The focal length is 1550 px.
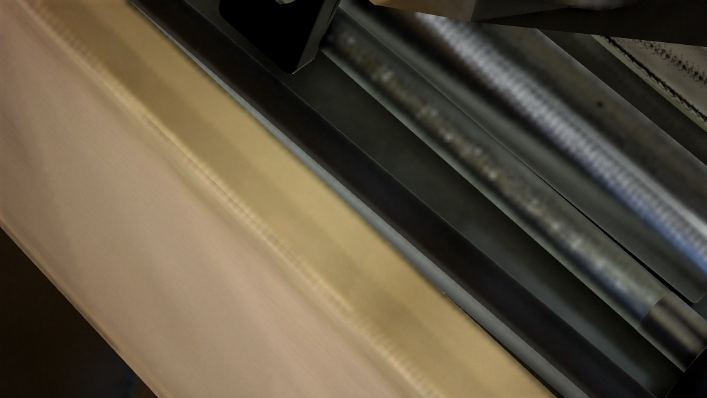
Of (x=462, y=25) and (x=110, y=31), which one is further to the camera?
(x=462, y=25)

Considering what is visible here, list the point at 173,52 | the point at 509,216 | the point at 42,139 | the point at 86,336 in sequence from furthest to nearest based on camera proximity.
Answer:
the point at 86,336 → the point at 509,216 → the point at 42,139 → the point at 173,52

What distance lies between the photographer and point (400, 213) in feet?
0.853

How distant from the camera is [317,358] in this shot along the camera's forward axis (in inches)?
8.55

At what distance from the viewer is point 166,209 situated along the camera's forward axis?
23.1 cm

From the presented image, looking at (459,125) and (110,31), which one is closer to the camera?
(110,31)

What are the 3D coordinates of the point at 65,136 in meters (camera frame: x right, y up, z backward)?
(-0.047, 0.010, -0.251)

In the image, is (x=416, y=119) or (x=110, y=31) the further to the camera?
(x=416, y=119)

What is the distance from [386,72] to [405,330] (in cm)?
11.2

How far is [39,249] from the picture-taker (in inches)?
12.74

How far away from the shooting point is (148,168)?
0.225 meters

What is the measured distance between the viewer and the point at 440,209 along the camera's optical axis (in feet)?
1.011

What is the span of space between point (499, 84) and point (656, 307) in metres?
0.051

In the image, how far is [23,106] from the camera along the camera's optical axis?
0.260 metres

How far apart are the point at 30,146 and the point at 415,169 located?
3.15 inches

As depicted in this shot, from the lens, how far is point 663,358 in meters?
0.290

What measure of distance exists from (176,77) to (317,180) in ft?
0.086

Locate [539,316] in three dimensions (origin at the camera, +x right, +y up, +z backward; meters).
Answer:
(0.030, -0.019, -0.248)

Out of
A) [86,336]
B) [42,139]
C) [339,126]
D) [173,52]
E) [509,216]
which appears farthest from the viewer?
[86,336]

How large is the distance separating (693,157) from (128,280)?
0.352 feet

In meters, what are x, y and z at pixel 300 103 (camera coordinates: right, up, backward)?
(-0.009, 0.017, -0.272)

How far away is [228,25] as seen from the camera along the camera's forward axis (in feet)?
1.094

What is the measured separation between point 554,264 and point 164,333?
0.077 metres
